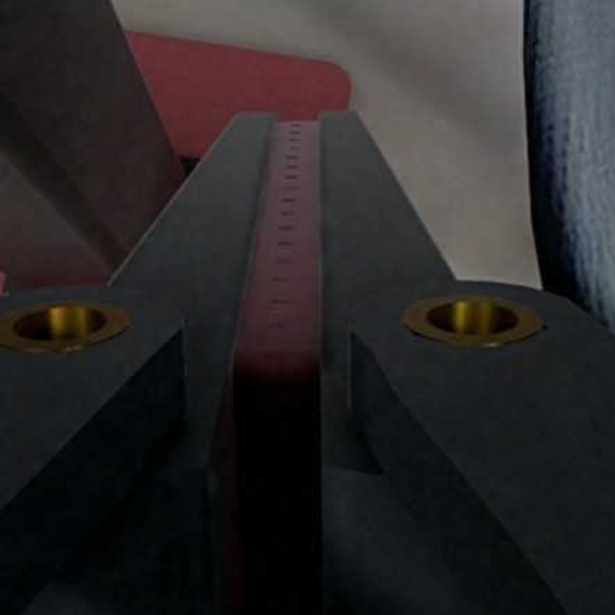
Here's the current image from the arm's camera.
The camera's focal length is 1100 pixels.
The camera sees point <576, 75> at a depth of 4.4 inches.
From the look of it, point <530, 171> is 4.4 inches from the camera.
Ranking point <42, 20> and point <312, 582> by depth, the farther comes out as point <42, 20>.
The camera is separated from point <304, 561> by 2.5 inches.
Measured from the camera, point <302, 240> is 3.1 inches away.
The Euclidean distance from point <42, 20> to point <530, 171> measures 21.7 inches.
In camera coordinates, point <163, 498> has a depth of 1.8 inches.
